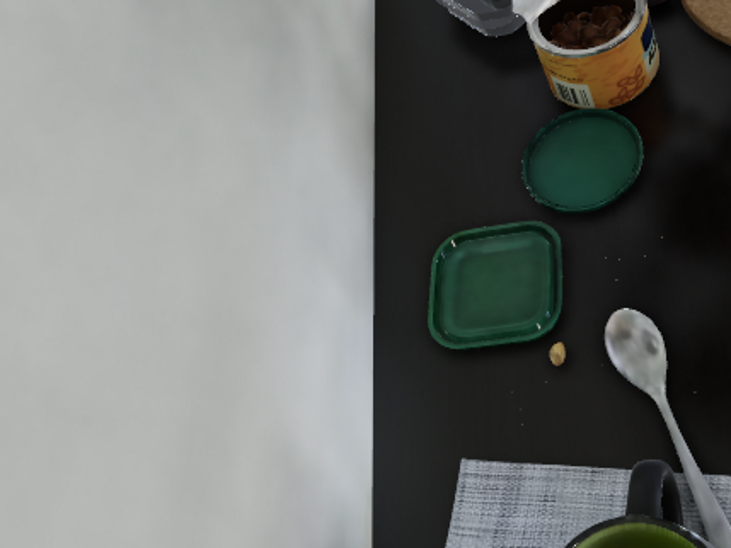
camera depth of the green rectangular lid @ (498, 290) (inches)	30.6
camera range to the silver spoon @ (633, 358) (inches)	28.1
spatial distance point (379, 249) to the green rectangular lid @ (498, 290) (inches)	3.9
the tin @ (544, 0) distance from lens (inches)	31.7
depth at point (641, 16) (inches)	30.4
3D dist the tin @ (544, 0) to the silver spoon @ (633, 358) (inches)	10.3
